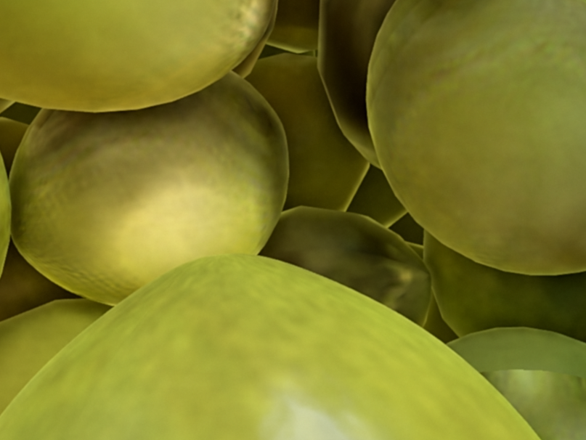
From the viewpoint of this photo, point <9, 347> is 7.0 inches away.
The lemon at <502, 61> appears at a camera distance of 5.7 inches.
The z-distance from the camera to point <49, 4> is 5.0 inches.
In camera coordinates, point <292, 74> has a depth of 9.0 inches.
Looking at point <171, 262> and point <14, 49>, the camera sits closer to point <14, 49>.
